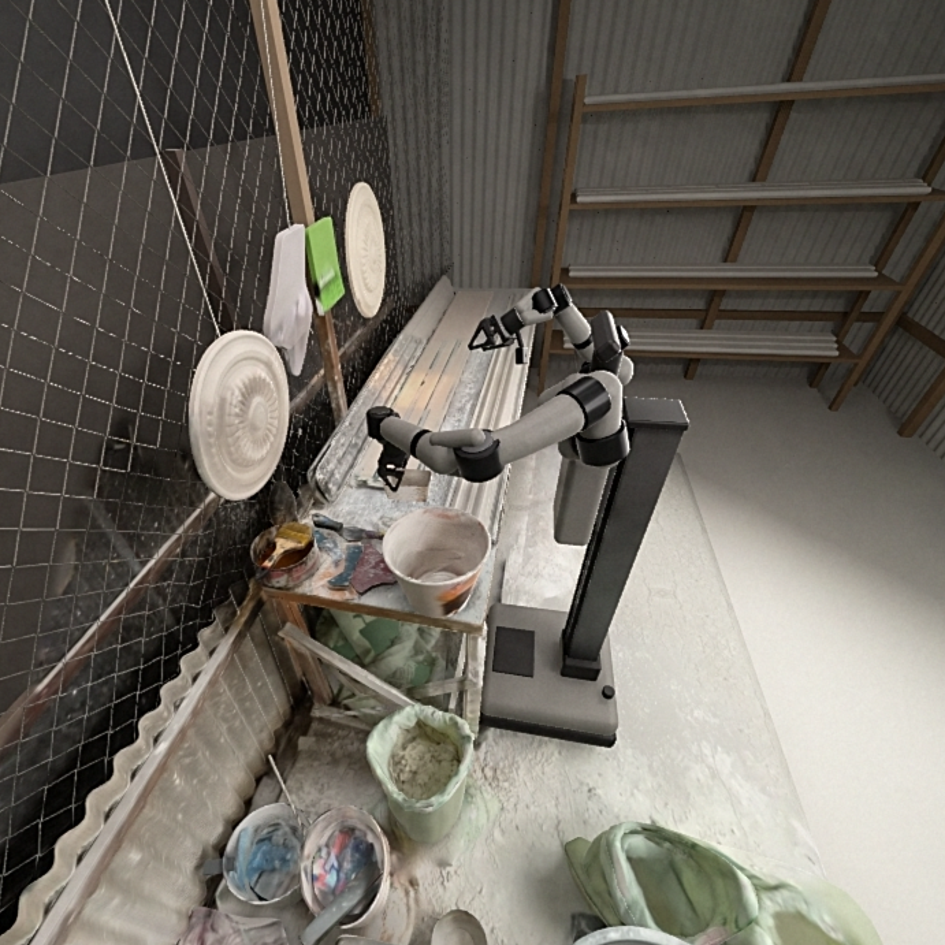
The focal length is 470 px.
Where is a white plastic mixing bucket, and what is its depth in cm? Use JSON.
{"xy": [454, 546], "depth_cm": 124.4}
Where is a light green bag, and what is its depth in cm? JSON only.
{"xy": [674, 892], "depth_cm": 121.9}
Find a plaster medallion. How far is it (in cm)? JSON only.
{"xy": [363, 198], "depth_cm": 162.7}
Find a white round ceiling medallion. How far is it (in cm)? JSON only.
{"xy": [252, 427], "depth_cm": 112.9}
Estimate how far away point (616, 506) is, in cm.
117.7
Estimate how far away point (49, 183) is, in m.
0.904
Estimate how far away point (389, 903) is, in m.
1.408
